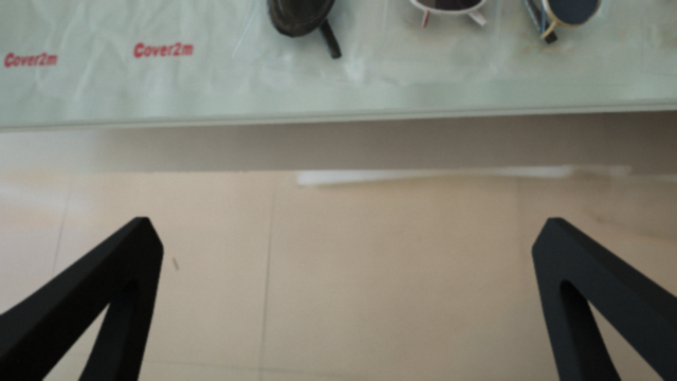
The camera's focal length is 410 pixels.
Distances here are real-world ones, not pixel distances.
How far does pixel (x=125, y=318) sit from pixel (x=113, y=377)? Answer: Approximately 0.5 inches.
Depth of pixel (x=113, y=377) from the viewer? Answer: Approximately 3.5 inches.
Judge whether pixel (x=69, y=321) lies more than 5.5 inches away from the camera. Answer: No.
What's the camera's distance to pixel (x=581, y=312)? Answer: Approximately 3.7 inches.
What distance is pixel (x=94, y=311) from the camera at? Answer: Approximately 3.1 inches.
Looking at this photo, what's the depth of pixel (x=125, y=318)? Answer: Approximately 3.7 inches.
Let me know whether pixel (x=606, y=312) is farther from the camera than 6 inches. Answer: No.
